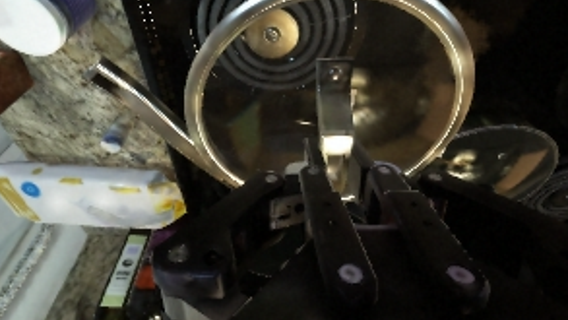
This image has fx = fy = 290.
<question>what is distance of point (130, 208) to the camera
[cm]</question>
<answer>51.0cm</answer>
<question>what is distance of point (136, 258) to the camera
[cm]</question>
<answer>57.4cm</answer>
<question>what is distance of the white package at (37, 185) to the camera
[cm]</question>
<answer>46.2cm</answer>
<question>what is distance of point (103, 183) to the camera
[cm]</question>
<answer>46.9cm</answer>
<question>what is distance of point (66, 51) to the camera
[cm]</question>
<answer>34.5cm</answer>
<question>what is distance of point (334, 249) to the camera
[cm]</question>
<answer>8.0cm</answer>
